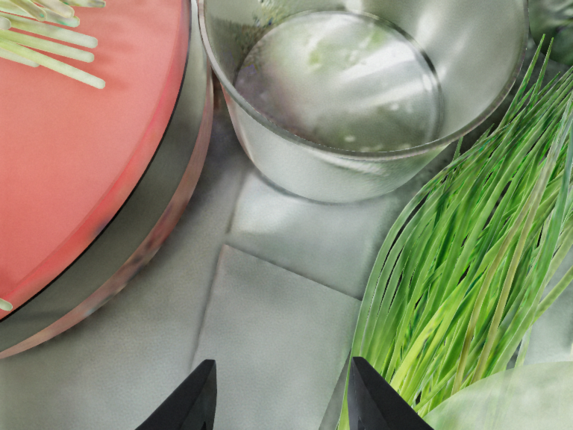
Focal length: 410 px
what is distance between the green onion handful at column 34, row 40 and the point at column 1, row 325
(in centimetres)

They're about 14.9 centimetres apart.

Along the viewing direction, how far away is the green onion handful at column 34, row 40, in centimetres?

Somewhere near 21.1 centimetres.

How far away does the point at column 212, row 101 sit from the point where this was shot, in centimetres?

It's 34.0 centimetres away.

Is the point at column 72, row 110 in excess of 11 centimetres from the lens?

Yes

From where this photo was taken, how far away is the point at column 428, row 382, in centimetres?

Roughly 27.9 centimetres from the viewpoint.

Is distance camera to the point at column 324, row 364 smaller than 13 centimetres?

No

